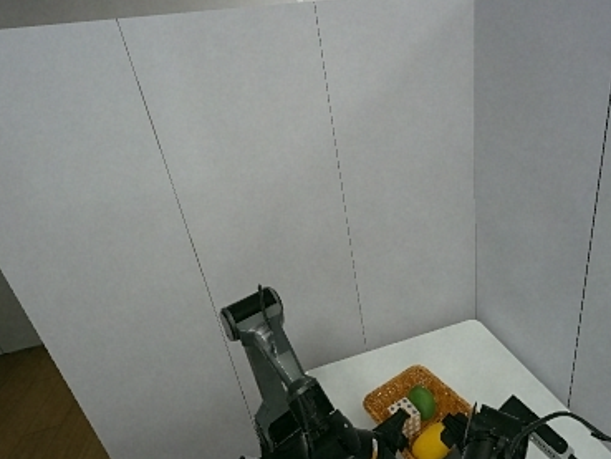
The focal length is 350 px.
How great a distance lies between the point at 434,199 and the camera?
98.9cm

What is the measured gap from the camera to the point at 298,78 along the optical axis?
32.89 inches

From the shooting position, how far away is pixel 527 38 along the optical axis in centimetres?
66.7

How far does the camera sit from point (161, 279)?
3.207 ft

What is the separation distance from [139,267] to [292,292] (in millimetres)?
390

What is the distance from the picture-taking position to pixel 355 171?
3.057 ft

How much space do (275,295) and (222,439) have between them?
2.633ft

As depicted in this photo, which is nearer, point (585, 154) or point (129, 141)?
point (585, 154)

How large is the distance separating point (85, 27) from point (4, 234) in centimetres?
48.5

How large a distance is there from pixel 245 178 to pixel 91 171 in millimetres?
326

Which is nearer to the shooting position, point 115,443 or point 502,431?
point 502,431

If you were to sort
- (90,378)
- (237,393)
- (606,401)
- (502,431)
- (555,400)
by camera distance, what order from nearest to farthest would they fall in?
(502,431) < (606,401) < (555,400) < (90,378) < (237,393)

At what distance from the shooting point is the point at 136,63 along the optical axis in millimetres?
796

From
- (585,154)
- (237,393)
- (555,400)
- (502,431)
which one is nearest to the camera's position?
(502,431)

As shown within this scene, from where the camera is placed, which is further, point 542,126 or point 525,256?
point 525,256

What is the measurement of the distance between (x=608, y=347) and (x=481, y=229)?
17.84 inches

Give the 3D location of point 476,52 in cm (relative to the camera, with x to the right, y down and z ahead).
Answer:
(45.0, -46.2, 84.7)

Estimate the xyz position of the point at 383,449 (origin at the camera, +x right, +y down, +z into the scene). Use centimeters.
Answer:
(13.6, 36.2, 57.9)

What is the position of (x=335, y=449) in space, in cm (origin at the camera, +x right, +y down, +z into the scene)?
(4.9, 31.2, 51.0)

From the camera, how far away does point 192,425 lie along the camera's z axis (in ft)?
3.815

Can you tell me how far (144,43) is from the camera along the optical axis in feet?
2.572

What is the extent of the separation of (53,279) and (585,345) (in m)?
1.226

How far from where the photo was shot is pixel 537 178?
0.726 metres
